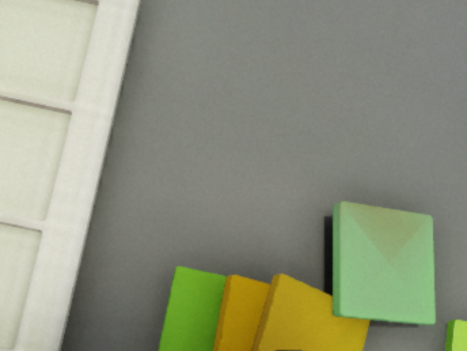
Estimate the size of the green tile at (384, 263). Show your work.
Real size ≈ 2.7 cm
Endpoints: (384, 208), (384, 321)
Size in the image = 321 - 208 = 113 px
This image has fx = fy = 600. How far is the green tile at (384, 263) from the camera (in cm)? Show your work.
Depth = focal length · real size / size in the image = 600 · 2.7 / 113 = 14.3 cm
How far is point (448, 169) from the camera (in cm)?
15.2
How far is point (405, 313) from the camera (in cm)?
13.9
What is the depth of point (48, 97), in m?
0.144
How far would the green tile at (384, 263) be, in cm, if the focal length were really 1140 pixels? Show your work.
Depth = focal length · real size / size in the image = 1140 · 2.7 / 113 = 27.2 cm
